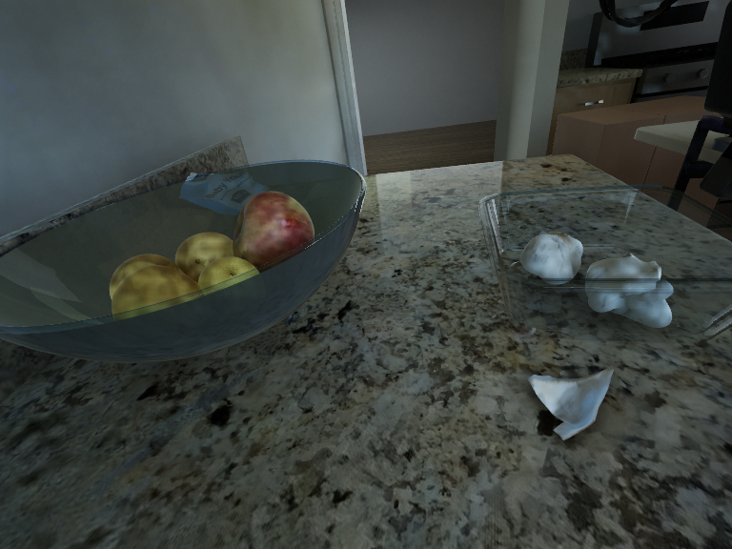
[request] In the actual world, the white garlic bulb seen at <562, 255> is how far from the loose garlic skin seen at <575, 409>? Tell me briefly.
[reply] Somewhere around 12 cm.
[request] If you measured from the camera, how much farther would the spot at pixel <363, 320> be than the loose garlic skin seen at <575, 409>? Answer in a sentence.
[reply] The spot at pixel <363, 320> sits 9 cm further back.
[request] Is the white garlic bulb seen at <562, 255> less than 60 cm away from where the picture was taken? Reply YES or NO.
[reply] YES
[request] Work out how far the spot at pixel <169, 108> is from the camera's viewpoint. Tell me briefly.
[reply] Roughly 50 cm from the viewpoint.
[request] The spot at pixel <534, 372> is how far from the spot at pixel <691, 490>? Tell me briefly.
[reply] Just about 8 cm.
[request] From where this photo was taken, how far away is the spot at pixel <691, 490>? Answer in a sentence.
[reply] I'd estimate 15 cm.
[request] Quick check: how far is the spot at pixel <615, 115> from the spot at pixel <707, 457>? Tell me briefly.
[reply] Estimated: 160 cm.
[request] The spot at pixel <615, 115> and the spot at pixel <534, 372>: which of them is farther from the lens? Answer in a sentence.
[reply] The spot at pixel <615, 115> lies farther out.
